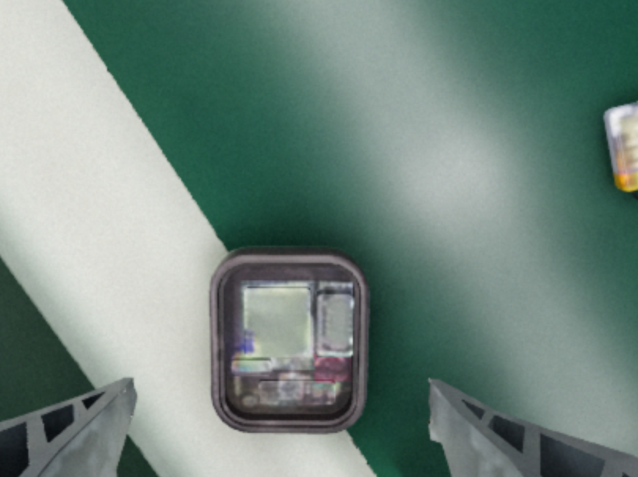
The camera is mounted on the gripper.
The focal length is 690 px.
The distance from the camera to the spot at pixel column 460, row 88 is 15.3 centimeters.
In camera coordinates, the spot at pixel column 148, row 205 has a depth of 15.6 centimeters.
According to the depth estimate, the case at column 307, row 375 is 16.1 centimeters from the camera.
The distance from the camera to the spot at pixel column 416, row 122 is 15.4 centimeters.
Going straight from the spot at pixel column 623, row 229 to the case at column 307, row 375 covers 7.9 centimeters.
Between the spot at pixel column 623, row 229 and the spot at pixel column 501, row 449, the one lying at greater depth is the spot at pixel column 623, row 229.
